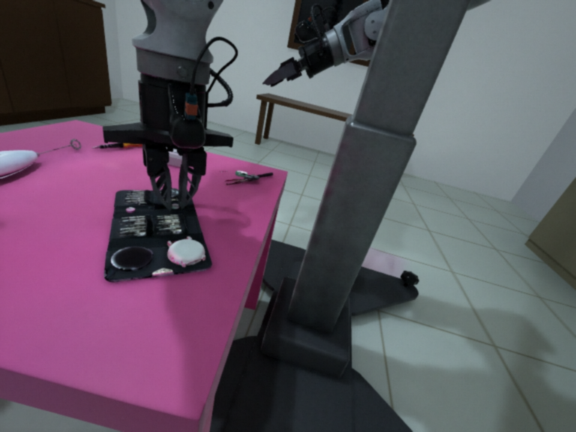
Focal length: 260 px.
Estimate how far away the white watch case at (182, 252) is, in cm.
29.6
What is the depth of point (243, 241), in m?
0.373
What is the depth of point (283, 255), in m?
1.029
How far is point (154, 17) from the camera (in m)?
0.291
